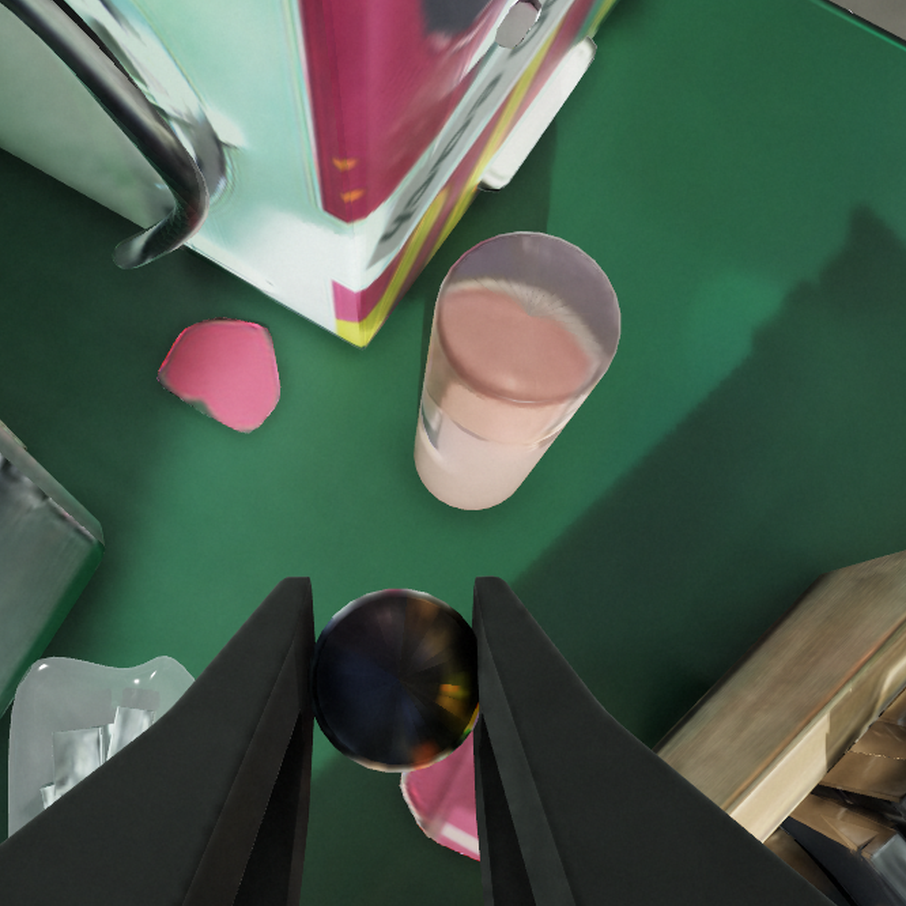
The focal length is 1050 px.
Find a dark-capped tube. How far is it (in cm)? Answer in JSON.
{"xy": [415, 689], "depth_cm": 10.7}
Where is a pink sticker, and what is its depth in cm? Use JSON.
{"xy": [225, 387], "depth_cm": 32.5}
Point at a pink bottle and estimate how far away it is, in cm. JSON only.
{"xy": [480, 416], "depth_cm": 21.0}
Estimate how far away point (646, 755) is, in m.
0.075
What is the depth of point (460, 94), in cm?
24.3
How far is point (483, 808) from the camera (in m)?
0.103
